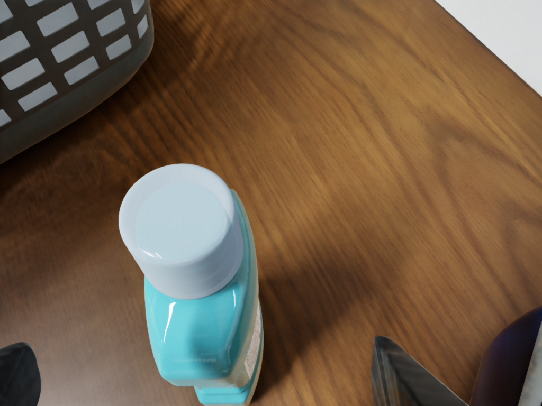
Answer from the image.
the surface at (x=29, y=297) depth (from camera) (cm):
29
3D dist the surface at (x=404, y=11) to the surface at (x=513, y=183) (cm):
21
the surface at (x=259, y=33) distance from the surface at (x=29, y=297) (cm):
30
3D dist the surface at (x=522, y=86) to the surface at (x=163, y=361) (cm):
38
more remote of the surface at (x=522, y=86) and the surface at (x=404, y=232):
surface at (x=522, y=86)
